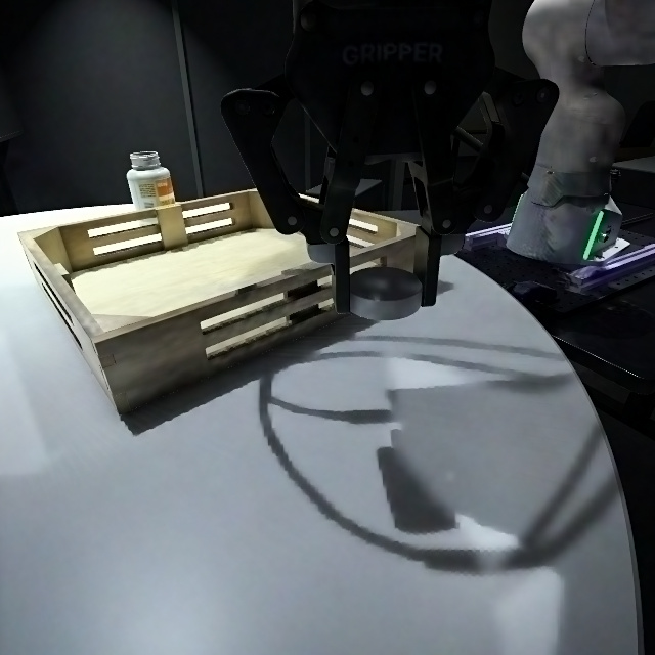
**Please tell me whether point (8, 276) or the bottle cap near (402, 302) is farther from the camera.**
Point (8, 276).

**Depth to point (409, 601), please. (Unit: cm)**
16.9 centimetres.

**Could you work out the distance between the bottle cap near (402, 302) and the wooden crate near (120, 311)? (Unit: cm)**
28.3 centimetres.

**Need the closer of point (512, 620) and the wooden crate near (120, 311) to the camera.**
Point (512, 620).

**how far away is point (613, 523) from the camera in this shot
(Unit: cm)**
19.6 centimetres.

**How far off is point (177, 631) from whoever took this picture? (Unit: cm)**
16.2 centimetres.

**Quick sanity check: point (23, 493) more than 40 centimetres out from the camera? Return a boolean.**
False

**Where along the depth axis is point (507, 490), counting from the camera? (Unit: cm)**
21.3 centimetres.

